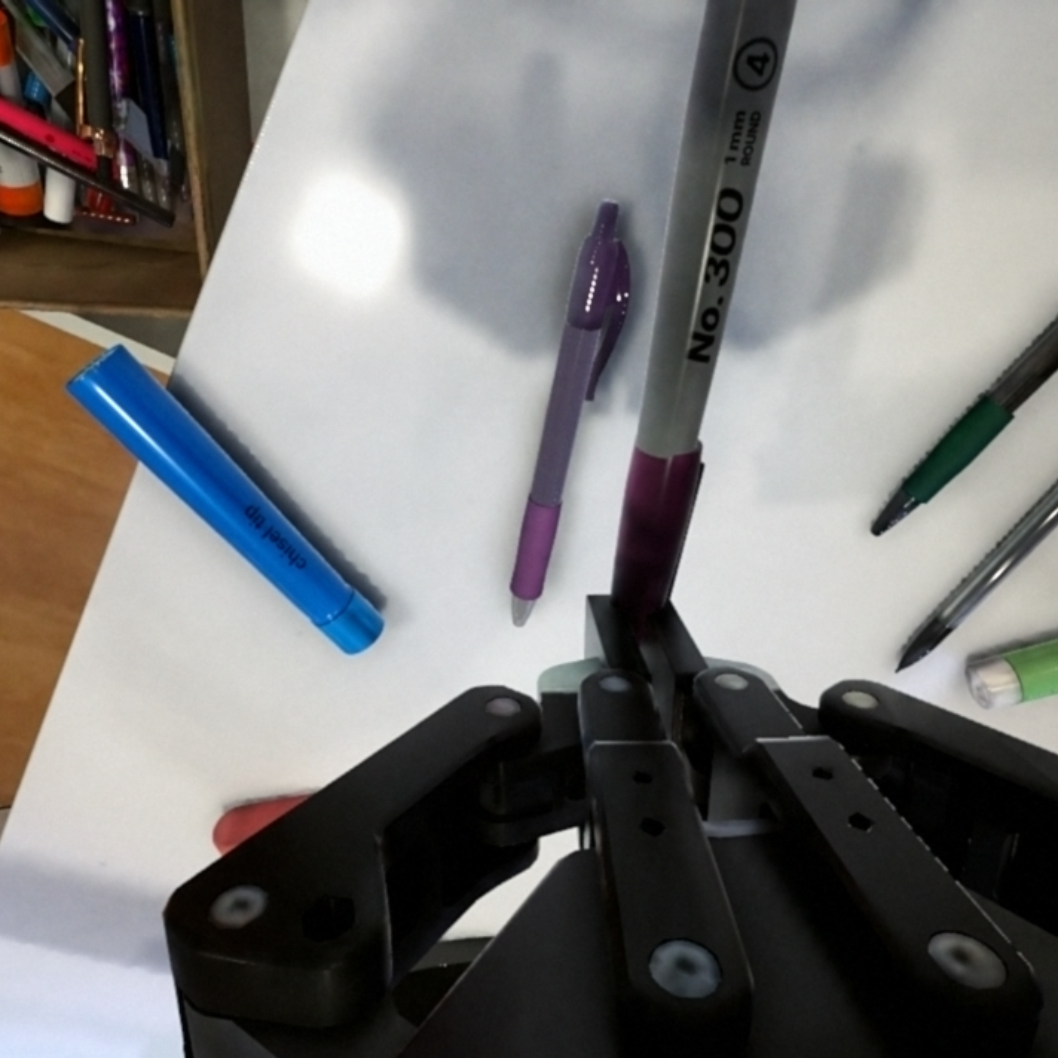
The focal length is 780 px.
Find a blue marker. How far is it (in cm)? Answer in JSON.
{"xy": [281, 559], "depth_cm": 23.7}
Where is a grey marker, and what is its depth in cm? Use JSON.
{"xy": [714, 235], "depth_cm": 11.4}
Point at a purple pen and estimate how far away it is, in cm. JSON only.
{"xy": [601, 283], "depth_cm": 20.5}
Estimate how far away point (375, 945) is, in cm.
7.6
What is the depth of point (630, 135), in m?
0.195
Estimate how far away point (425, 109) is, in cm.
18.8
